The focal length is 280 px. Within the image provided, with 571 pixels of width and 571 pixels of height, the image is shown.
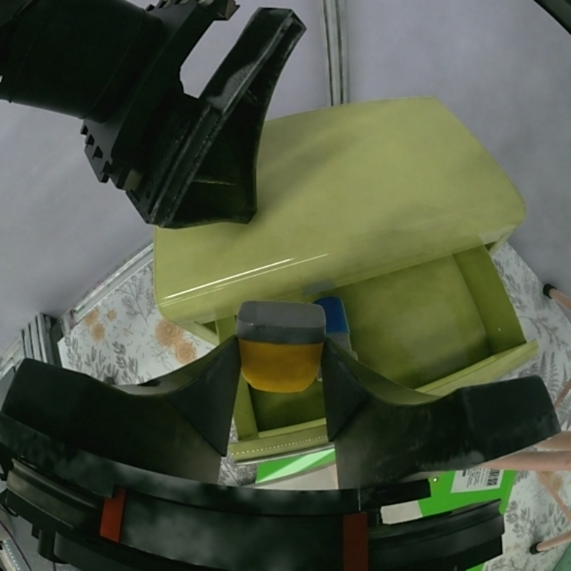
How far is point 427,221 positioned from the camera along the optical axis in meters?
0.158

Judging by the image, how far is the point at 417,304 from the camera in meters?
0.239

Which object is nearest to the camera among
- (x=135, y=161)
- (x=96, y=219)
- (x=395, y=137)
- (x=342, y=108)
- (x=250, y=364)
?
(x=135, y=161)

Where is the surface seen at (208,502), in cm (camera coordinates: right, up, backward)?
(-0.8, -2.3, -2.3)

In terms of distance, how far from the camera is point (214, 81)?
3.39 inches

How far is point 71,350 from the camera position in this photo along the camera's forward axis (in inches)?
14.55

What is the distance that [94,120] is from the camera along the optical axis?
3.44 inches

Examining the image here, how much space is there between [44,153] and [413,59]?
51.6 cm

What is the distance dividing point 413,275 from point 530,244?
0.236 metres

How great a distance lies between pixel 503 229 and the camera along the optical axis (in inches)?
6.57

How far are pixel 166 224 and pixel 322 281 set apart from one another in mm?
103

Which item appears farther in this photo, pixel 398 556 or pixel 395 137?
pixel 395 137

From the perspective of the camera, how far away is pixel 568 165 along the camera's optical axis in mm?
176

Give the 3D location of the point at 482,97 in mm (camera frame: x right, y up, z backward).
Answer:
(240, 230, -228)

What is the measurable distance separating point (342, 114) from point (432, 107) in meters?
0.093

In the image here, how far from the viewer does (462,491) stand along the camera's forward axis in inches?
8.40

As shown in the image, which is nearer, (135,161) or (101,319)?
(135,161)
